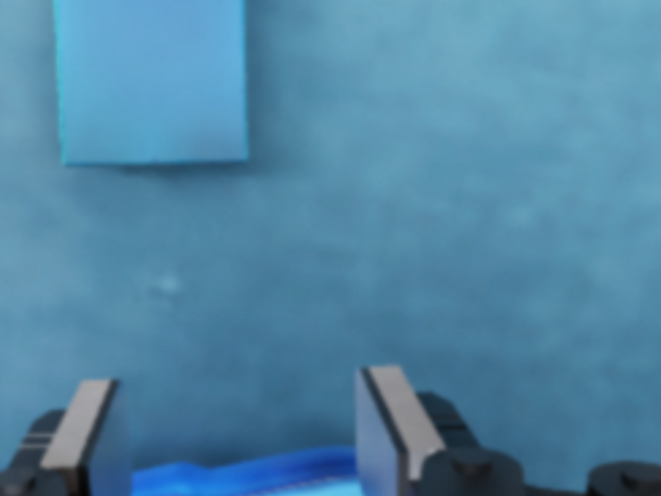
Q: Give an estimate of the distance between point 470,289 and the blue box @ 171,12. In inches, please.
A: Looks like 5.3 inches.
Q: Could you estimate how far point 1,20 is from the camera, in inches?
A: 11.3 inches, roughly.
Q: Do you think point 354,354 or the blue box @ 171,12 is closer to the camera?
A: It's the blue box @ 171,12.
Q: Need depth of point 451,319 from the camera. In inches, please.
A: It's about 12.5 inches away.
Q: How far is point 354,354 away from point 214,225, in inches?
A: approx 2.5 inches
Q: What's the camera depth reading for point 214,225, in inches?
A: Somewhere near 11.9 inches.
